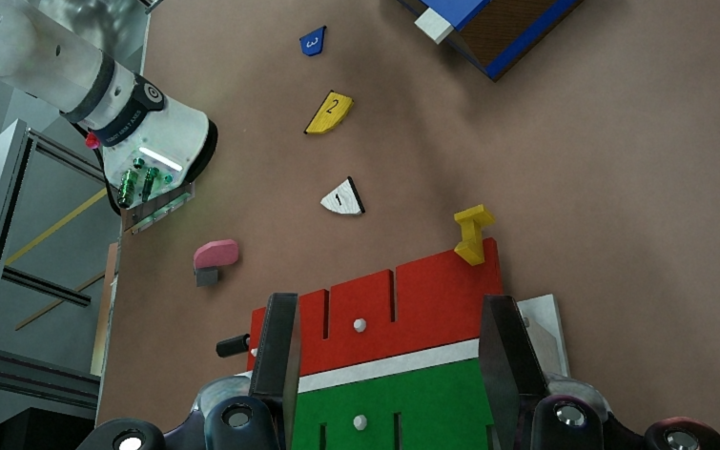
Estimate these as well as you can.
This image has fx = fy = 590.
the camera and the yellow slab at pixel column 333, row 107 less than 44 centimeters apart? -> No
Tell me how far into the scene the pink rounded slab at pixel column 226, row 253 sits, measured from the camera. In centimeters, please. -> 83.6
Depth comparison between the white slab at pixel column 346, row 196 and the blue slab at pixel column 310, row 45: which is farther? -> blue slab
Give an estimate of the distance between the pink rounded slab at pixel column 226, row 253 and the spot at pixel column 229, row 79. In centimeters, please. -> 41.0
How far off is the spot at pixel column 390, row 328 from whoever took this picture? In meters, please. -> 0.530
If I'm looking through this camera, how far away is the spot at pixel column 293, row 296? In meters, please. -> 0.144
